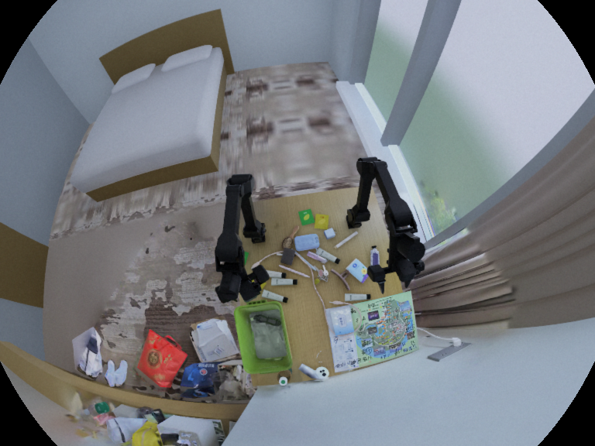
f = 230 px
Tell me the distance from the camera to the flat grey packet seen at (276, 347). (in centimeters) 84.7 cm.
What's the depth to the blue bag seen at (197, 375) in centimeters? 124.9 cm.
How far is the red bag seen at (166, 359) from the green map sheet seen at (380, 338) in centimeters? 160.2 cm.
